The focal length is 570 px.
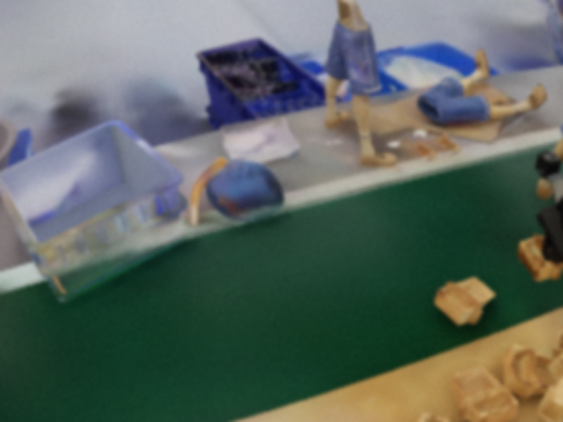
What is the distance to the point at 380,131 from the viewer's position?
47.34 inches

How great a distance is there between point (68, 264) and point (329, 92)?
0.630 metres

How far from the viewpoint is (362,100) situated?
1.043 metres

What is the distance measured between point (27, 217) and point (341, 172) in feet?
2.011

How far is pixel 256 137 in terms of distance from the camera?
3.985ft

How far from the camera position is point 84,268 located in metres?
0.856

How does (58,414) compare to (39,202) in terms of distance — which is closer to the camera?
(58,414)

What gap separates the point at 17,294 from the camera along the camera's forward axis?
90.2cm

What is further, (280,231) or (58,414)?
(280,231)

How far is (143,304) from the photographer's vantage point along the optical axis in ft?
2.831

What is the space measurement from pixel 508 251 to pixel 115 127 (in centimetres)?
74.8

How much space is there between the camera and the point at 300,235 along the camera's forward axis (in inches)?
38.04

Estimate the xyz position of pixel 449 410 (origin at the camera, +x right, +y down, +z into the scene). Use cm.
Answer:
(21.6, 24.8, 66.5)

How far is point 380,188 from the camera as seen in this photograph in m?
1.057

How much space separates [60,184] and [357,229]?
1.856 ft

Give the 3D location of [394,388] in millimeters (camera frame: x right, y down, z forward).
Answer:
(149, 227, 699)
